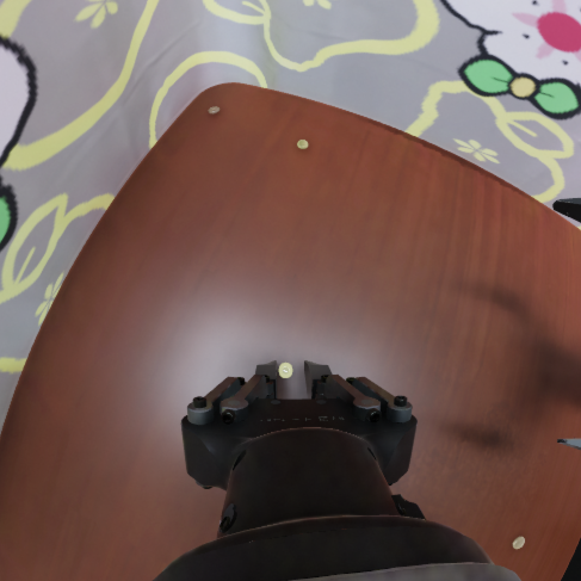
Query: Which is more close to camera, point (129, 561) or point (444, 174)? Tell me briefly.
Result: Pretty sure it's point (129, 561).
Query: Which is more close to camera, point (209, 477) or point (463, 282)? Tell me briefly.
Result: Pretty sure it's point (209, 477).
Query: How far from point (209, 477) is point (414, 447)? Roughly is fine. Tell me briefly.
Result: It's about 7 inches.
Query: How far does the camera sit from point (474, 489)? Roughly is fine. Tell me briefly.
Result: Point (474, 489) sits about 8 inches away.
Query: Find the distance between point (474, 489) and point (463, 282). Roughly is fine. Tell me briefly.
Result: I'd say 7 inches.
